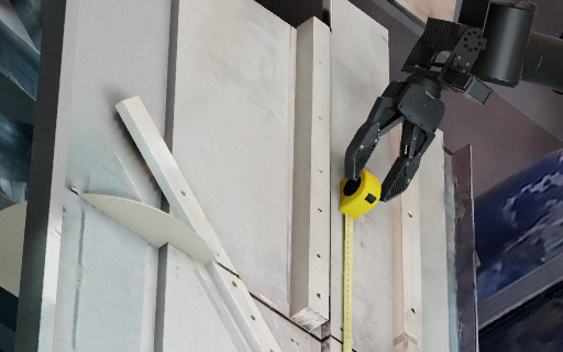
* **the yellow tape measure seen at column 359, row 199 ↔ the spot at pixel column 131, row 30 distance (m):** 0.4
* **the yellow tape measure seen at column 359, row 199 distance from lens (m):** 4.5
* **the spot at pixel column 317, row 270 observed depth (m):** 4.3
